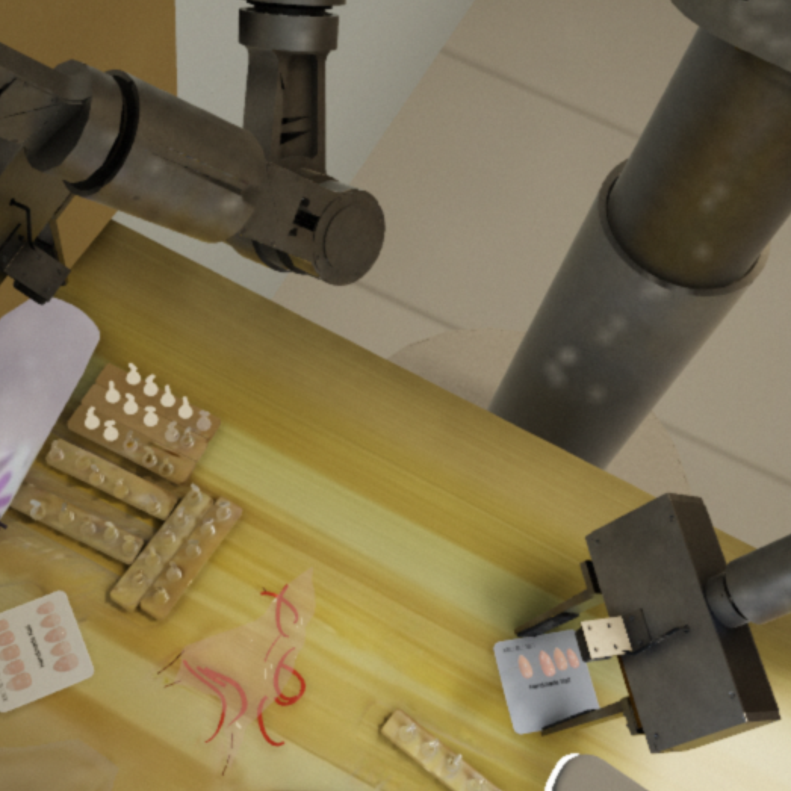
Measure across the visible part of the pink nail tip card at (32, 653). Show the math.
Actual size ≈ 7.4 cm
Edge pixels: (15, 608), (48, 695)
Apparent size = √((48 - 15)² + (695 - 608)²) = 93 px
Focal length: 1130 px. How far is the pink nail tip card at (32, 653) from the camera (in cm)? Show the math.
Distance from the camera = focal length × actual size / apparent size = 1130 × 7.4 / 93 = 89.9 cm
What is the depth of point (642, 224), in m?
0.945
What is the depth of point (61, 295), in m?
1.026
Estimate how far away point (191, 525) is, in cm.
92.9
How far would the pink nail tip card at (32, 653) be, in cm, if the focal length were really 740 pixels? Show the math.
Distance from the camera = focal length × actual size / apparent size = 740 × 7.4 / 93 = 58.9 cm
